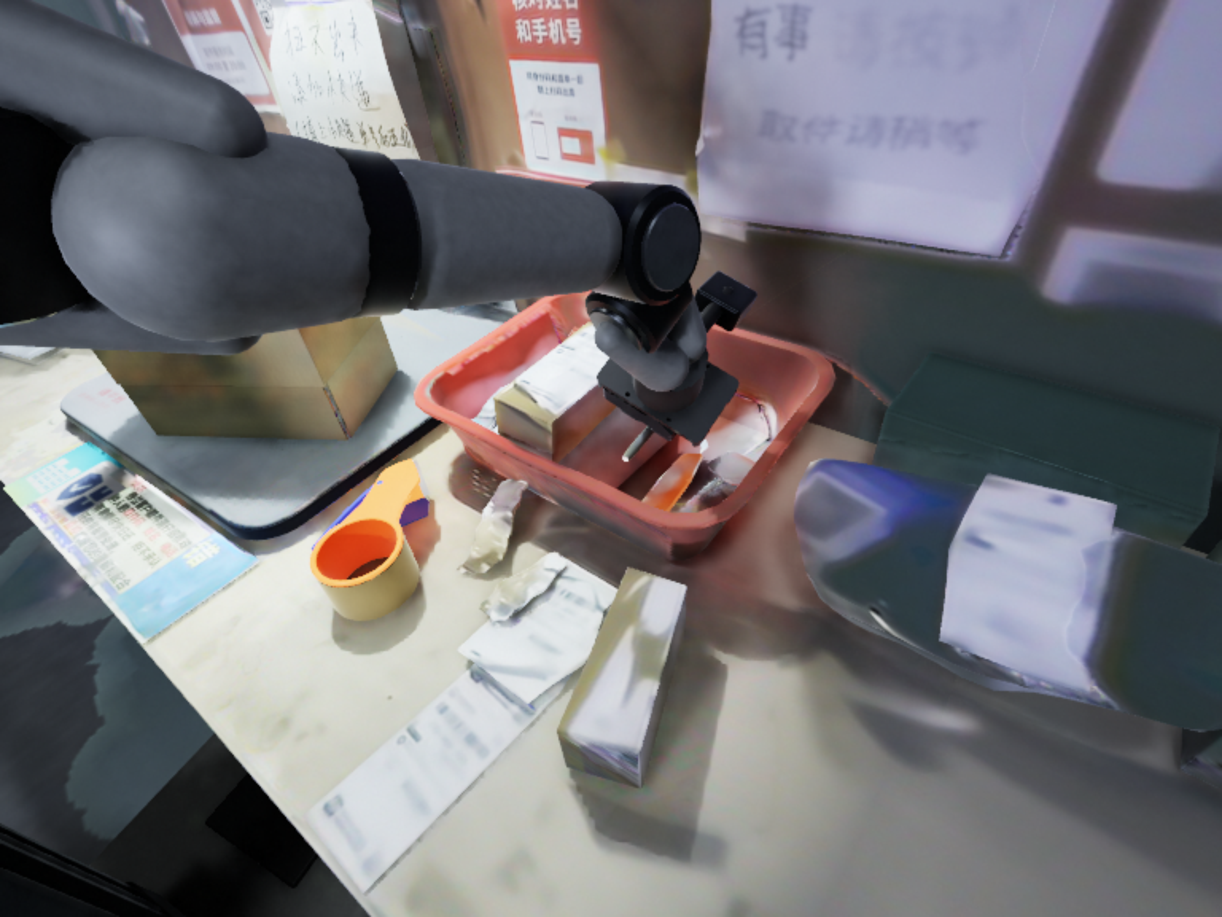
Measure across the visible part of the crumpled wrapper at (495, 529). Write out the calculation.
Physical size ≈ 10.2 cm
Endpoints: (476, 572), (517, 481)
Apparent size = √((517 - 476)² + (572 - 481)²) = 100 px
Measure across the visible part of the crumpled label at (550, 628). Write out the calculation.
Physical size ≈ 12.7 cm
Endpoints: (495, 679), (603, 581)
Apparent size = √((603 - 495)² + (679 - 581)²) = 146 px
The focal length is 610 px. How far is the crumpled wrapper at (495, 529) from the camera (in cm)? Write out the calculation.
Distance from the camera = focal length × physical size / apparent size = 610 × 10.2 / 100 = 62.2 cm
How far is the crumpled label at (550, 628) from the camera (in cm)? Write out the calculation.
Distance from the camera = focal length × physical size / apparent size = 610 × 12.7 / 146 = 53.1 cm
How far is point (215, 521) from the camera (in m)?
0.65
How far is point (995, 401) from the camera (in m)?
0.52
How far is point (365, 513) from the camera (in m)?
0.58
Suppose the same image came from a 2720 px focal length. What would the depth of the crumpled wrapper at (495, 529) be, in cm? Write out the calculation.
Distance from the camera = focal length × physical size / apparent size = 2720 × 10.2 / 100 = 277.4 cm
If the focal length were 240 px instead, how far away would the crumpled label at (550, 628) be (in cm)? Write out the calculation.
Distance from the camera = focal length × physical size / apparent size = 240 × 12.7 / 146 = 20.9 cm
